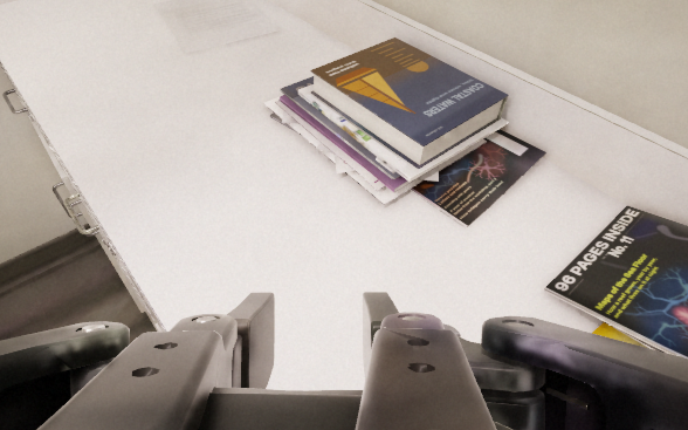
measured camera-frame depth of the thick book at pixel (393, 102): 658 mm
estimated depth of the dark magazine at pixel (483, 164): 680 mm
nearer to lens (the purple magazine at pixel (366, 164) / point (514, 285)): point (514, 285)
